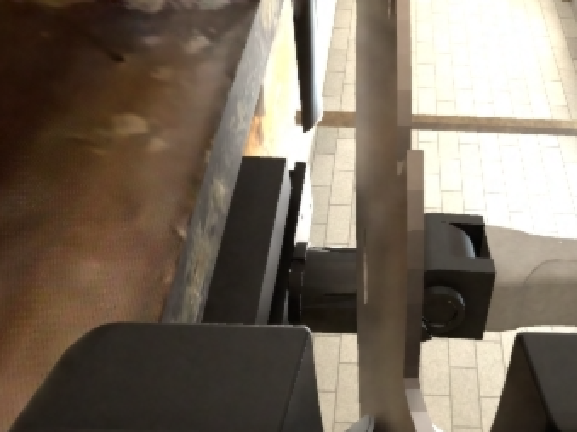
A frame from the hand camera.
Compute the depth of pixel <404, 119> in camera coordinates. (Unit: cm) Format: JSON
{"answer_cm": 8.5}
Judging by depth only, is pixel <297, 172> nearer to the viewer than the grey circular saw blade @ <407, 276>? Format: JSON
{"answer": false}
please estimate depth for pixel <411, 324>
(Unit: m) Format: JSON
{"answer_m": 0.080}
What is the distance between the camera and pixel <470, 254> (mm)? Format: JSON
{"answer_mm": 408}
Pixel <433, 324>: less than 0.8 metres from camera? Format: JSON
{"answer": true}
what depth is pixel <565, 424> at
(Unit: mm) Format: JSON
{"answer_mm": 40}
